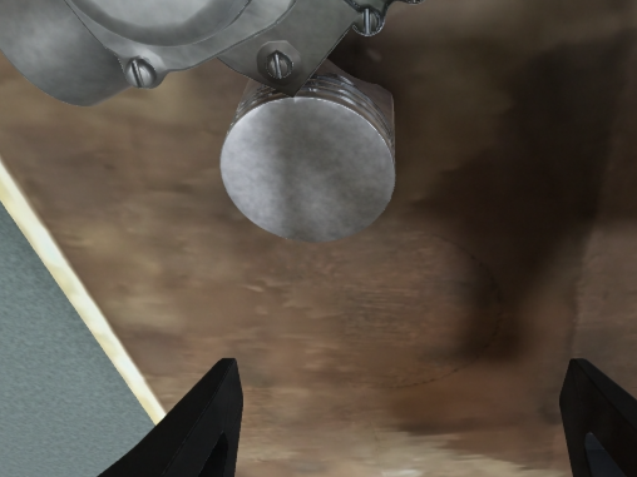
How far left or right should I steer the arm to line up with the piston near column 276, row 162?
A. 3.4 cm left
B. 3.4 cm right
A. 3.4 cm left
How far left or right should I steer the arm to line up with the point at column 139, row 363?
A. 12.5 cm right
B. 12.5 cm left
B. 12.5 cm left
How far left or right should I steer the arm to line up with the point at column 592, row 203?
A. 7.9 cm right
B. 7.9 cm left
A. 7.9 cm right
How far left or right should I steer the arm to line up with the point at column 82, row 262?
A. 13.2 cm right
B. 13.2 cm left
B. 13.2 cm left
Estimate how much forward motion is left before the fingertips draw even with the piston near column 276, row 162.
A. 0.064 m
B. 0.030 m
A. 0.064 m
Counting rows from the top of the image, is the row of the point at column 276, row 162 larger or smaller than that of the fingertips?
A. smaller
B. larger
A. smaller
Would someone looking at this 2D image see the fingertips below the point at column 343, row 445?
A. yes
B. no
B. no
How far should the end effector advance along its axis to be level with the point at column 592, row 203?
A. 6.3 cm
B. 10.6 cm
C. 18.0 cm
B. 10.6 cm
